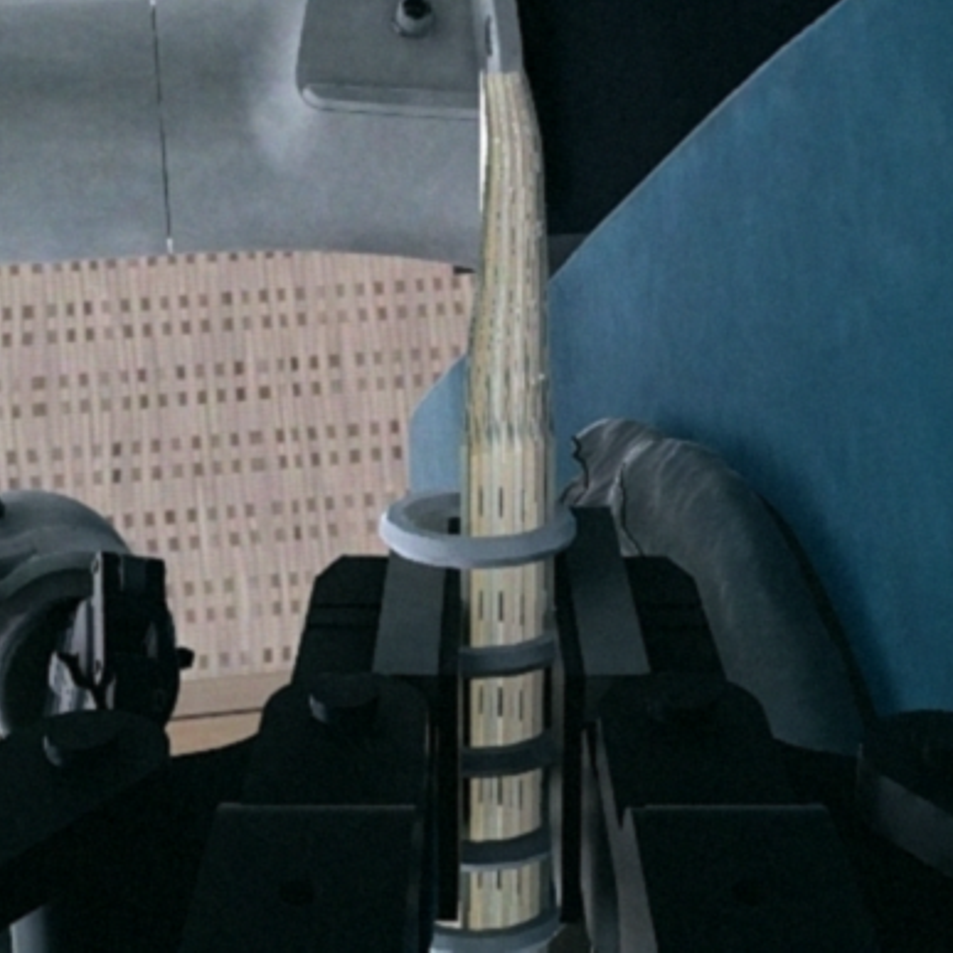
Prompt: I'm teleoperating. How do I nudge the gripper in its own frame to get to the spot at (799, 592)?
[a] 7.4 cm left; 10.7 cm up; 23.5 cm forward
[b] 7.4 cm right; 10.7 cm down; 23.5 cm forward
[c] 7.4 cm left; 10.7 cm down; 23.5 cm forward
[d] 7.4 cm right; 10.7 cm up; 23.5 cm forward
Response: [b] 7.4 cm right; 10.7 cm down; 23.5 cm forward

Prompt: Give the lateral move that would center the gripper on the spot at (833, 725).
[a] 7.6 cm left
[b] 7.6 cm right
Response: [b] 7.6 cm right

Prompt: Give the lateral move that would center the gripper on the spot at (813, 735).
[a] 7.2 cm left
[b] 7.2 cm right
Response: [b] 7.2 cm right

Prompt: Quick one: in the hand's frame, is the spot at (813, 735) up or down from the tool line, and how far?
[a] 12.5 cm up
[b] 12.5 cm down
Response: [b] 12.5 cm down

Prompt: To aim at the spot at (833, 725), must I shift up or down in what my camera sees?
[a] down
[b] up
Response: [a] down

